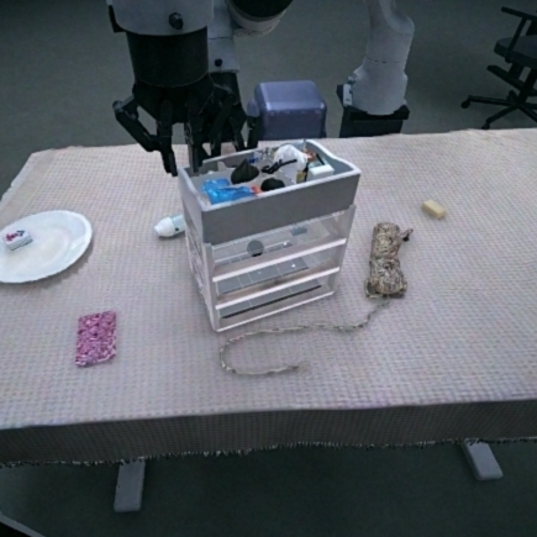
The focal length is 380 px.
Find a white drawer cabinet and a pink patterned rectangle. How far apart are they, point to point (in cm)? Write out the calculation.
White drawer cabinet: at (280, 217), depth ≈ 47.7 cm
Pink patterned rectangle: at (89, 335), depth ≈ 58.1 cm
Gap in the image plane ≈ 33.5 cm
Depth gap = 58.1 − 47.7 = 10.4 cm
Total distance = √(gap in the image plane² + depth gap²) = √(33.5² + 10.4²) = 35.1 cm
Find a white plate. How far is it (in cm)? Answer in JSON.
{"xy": [63, 249], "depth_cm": 71.9}
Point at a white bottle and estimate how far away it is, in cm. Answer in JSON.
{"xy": [170, 225], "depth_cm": 72.5}
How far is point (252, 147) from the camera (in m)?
0.640
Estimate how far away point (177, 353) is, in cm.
56.0
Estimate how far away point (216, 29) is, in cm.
56.2
